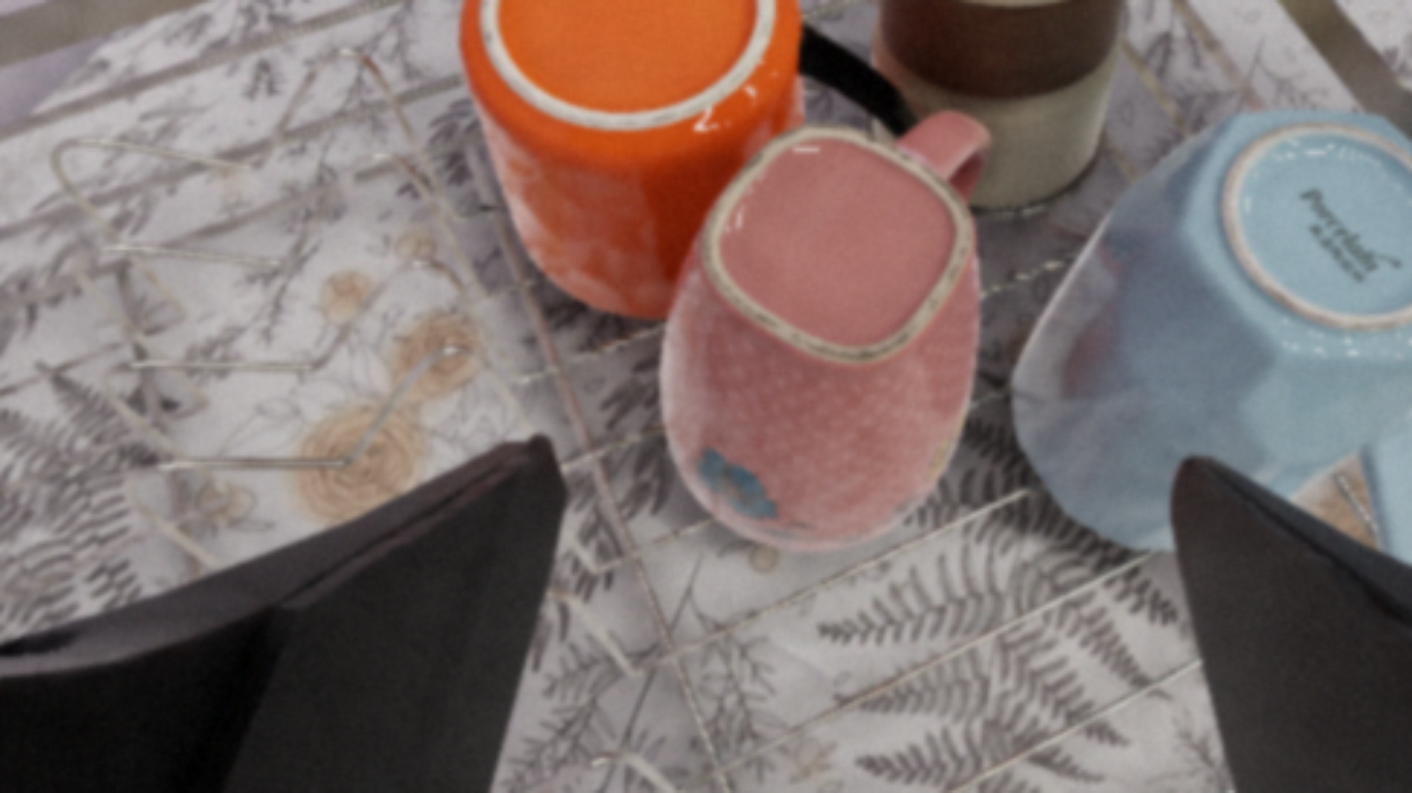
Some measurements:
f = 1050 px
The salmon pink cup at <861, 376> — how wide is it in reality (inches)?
Roughly 2.6 in
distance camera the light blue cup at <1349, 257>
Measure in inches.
Roughly 8.0 in
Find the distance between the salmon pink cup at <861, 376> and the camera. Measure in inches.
Roughly 7.9 in
